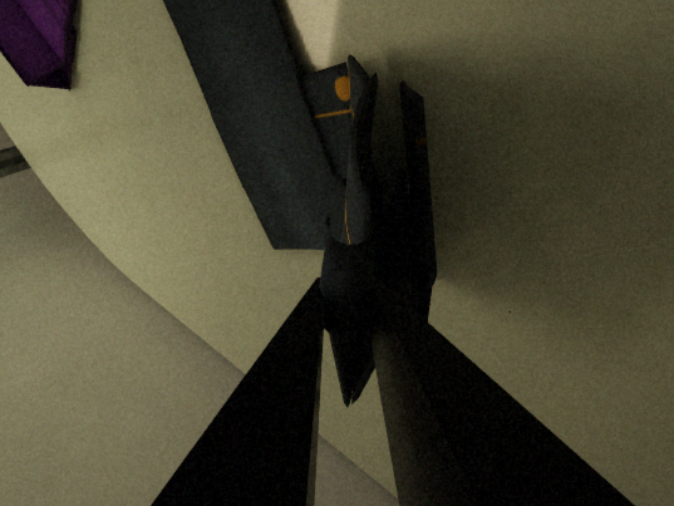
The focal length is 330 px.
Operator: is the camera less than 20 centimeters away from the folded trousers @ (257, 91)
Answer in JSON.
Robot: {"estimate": false}
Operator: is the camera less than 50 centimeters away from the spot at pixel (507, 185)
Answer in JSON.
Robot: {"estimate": true}
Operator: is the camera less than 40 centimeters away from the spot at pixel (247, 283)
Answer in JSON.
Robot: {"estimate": false}
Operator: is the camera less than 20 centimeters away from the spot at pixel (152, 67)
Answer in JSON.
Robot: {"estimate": false}
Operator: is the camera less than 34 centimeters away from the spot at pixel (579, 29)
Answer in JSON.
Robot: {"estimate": true}
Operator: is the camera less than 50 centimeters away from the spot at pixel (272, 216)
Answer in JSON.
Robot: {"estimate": true}
